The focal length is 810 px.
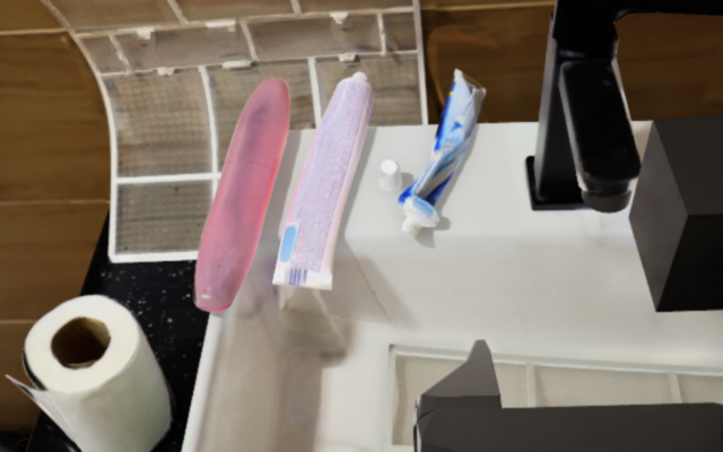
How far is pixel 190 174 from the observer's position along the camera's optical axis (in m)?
0.691

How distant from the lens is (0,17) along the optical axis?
0.644 meters

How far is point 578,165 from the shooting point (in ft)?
1.250

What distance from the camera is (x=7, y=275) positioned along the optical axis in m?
0.899

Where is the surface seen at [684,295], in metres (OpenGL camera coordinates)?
(0.053, -0.011, -0.133)

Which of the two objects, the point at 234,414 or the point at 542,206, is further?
the point at 542,206

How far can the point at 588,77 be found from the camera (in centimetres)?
41.4

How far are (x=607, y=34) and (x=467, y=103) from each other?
0.518 feet

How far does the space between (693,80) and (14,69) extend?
1.852 feet

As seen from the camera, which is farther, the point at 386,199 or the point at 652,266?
the point at 386,199

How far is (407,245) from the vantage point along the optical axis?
50.4cm

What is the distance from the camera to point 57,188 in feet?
2.590

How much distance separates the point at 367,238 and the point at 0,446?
35.45 inches

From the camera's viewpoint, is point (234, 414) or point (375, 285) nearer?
point (234, 414)

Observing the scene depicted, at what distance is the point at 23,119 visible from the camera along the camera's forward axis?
724 mm

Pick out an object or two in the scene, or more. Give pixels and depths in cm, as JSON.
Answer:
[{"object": "black tap", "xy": [581, 111], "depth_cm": 39.9}, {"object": "blue toothpaste tube", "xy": [428, 182], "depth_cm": 50.3}, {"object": "lilac toothpaste tube", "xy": [320, 228], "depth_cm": 49.7}, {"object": "white cap", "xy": [390, 173], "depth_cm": 50.7}, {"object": "pink toothbrush case", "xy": [220, 279], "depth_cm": 46.1}, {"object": "toilet paper roll", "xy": [107, 387], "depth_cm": 49.6}]

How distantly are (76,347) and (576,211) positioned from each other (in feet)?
1.108

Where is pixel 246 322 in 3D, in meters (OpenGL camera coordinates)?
(-0.072, -0.060, -0.504)
